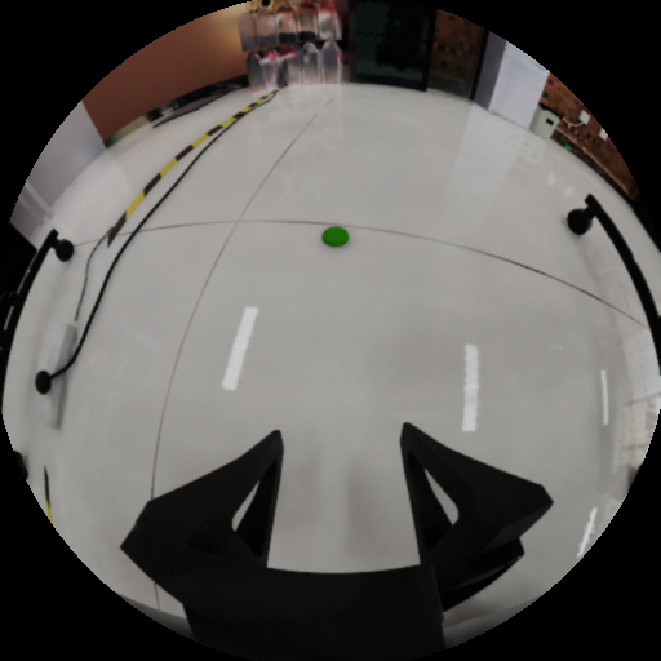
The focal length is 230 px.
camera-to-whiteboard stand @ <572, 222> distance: 26.2 cm
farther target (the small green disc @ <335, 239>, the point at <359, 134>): the point at <359, 134>
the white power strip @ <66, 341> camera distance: 20.0 cm
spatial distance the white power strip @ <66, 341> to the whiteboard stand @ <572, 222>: 96.8 cm
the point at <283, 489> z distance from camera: 15.7 cm
